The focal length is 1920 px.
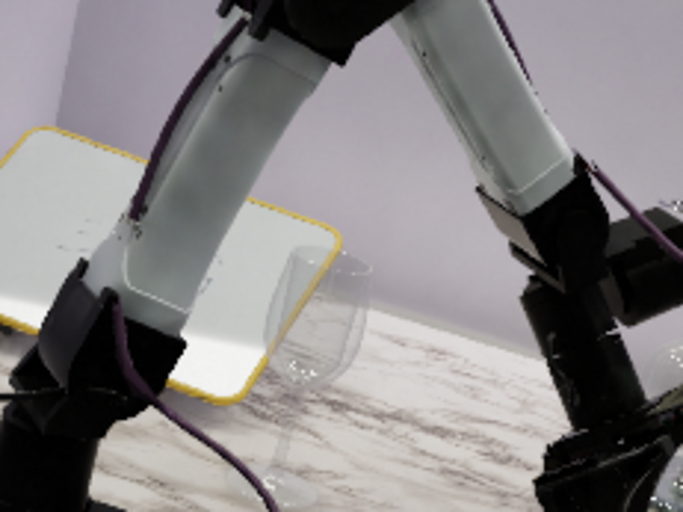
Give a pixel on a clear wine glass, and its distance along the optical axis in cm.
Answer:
(323, 318), 134.4 cm

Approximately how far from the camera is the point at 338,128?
1.957 meters

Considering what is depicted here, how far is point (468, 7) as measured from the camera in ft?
3.934

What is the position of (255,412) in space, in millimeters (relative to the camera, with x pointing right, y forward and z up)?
(-69, 1562, -127)

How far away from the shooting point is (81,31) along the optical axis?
1989 millimetres

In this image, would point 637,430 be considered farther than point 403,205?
No

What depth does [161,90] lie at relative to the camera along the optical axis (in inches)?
78.18

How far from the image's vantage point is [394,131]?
1946mm

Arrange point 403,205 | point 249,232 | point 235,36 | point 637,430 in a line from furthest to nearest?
point 403,205 > point 249,232 > point 637,430 > point 235,36

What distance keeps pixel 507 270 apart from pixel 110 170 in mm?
472

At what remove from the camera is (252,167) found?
3.872ft

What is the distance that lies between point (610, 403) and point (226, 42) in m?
0.372

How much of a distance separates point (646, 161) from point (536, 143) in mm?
671

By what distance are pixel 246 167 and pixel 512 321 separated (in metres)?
0.826

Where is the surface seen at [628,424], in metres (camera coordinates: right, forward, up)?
(0.195, 1.297, -0.115)

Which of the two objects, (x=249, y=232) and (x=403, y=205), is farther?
(x=403, y=205)

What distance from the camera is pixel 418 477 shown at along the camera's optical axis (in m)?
1.512

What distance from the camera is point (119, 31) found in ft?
6.501
